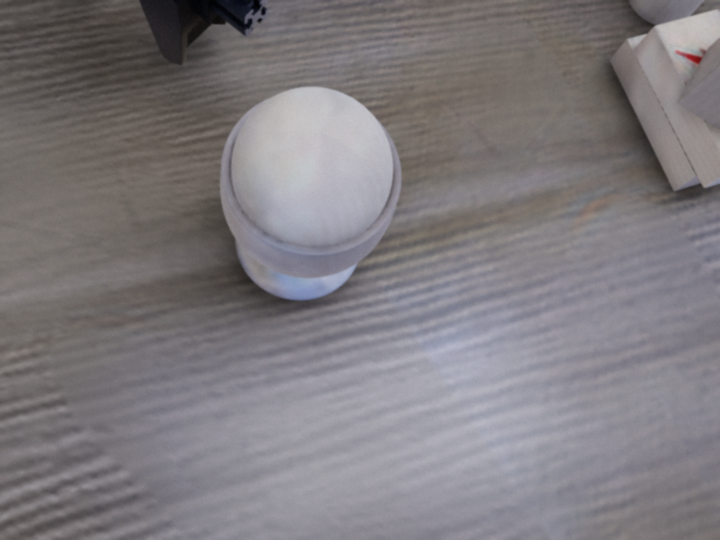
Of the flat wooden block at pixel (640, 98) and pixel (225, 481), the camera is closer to pixel (225, 481).
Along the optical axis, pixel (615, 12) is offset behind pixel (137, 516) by 8.2 cm.
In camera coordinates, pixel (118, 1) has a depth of 25.9 cm.
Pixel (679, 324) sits 25.4 cm from the camera.
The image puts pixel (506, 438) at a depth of 23.2 cm.
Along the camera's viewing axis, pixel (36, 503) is 20.6 cm out.
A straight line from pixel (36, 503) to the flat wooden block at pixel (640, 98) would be 25.3 cm long.
